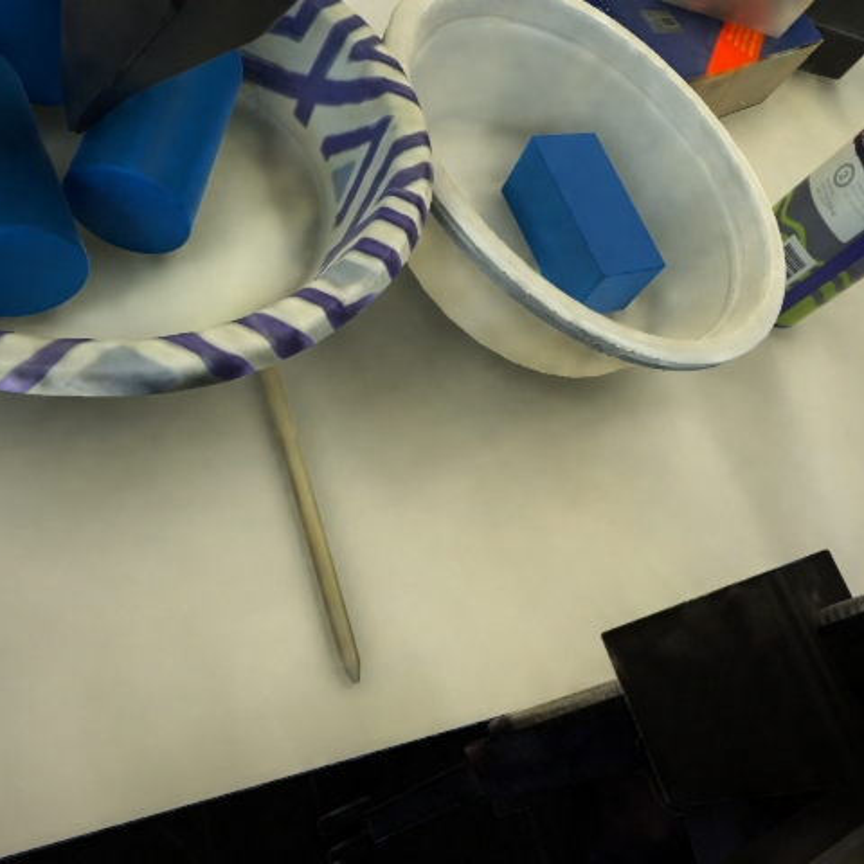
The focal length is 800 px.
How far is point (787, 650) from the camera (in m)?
0.133
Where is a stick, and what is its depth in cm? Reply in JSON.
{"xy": [326, 576], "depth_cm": 20.4}
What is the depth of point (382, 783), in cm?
92.8
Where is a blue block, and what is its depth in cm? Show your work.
Location: (609, 249)
Edge pixels: (532, 136), (624, 307)
Size in the image = √((624 - 532)² + (307 - 136)²) = 194 px
Real size ≈ 7.0 cm
Distance = focal length × real size / size in the image = 800 × 7.0 / 194 = 28.9 cm
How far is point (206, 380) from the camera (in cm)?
16.0
